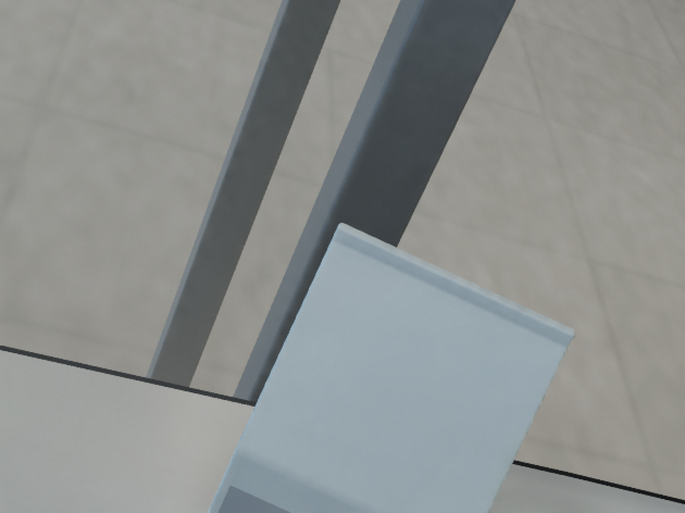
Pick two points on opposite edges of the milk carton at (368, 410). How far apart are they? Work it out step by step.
Real span ≈ 3.9 cm
Edges: (273, 366), (507, 474)
Span in pixels = √((507 − 273)² + (474 − 366)²) = 258 px
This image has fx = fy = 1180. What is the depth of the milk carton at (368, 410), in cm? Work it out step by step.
Depth = focal length × real span ÷ span in pixels = 1180 × 3.9 ÷ 258 = 17.8 cm
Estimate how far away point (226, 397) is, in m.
0.258
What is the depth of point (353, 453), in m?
0.177
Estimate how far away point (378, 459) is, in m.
0.177
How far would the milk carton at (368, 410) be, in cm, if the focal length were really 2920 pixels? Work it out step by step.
Depth = focal length × real span ÷ span in pixels = 2920 × 3.9 ÷ 258 = 44.1 cm
